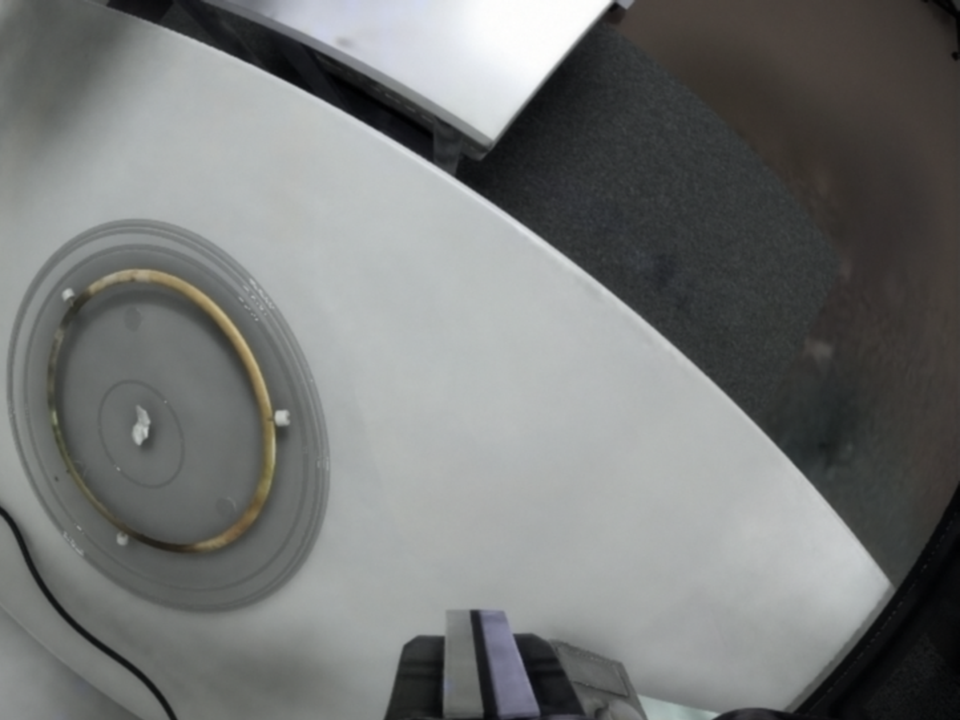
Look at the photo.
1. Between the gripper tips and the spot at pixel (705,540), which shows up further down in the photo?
the gripper tips
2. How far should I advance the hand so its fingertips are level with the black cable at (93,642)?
~18.8 cm
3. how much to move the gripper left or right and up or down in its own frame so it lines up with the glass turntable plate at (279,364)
left: 9.0 cm; up: 7.7 cm
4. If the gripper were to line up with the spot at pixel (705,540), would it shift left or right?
right
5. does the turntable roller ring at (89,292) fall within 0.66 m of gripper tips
yes
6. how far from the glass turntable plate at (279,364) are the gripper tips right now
~17.8 cm
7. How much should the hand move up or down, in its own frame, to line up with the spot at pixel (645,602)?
down: 8.0 cm
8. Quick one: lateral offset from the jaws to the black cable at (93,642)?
left: 29.7 cm
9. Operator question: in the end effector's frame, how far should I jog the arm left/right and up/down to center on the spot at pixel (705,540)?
right: 17.2 cm; down: 3.4 cm
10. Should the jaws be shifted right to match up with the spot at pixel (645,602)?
yes
